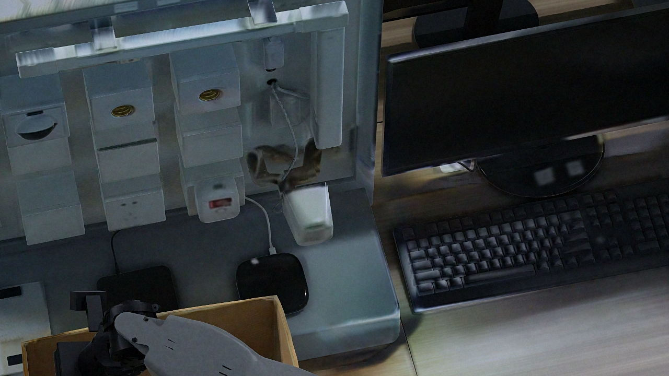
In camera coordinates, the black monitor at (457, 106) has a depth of 3.48 m.
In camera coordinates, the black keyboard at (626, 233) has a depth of 3.61 m.
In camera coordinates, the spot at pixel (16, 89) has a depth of 3.12 m.
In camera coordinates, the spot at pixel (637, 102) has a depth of 3.59 m.
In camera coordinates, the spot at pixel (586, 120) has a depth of 3.60 m.
